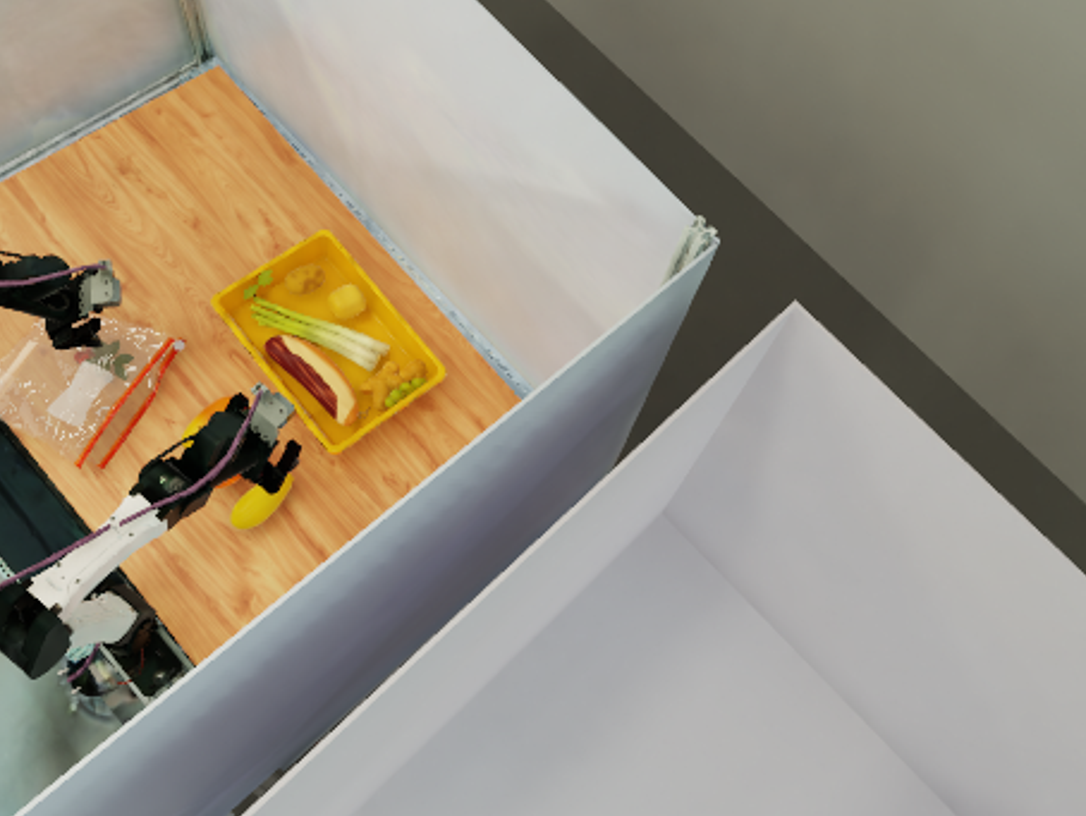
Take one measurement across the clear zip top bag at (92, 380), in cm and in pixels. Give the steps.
Real span: about 24.9 cm
Opposite edges: (21, 337), (145, 412)
Apparent span = sqrt((145 - 21)^2 + (412 - 337)^2) = 145 px
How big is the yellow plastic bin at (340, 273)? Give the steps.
Real span: about 37.2 cm
Opposite edges: (268, 261), (391, 416)
Apparent span = sqrt((391 - 268)^2 + (416 - 261)^2) = 198 px
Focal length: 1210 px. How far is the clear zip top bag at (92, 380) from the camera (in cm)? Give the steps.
Distance = focal length * real span / apparent span = 1210 * 24.9 / 145 = 207.8 cm
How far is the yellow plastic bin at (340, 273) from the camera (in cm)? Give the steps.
Distance = focal length * real span / apparent span = 1210 * 37.2 / 198 = 227.3 cm
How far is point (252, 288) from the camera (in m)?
2.233
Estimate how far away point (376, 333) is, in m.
2.299
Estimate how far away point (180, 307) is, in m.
2.249
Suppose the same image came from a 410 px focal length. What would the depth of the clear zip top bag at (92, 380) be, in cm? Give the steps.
Distance = focal length * real span / apparent span = 410 * 24.9 / 145 = 70.4 cm
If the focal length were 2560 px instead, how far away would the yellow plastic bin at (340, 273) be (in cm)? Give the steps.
Distance = focal length * real span / apparent span = 2560 * 37.2 / 198 = 481.0 cm
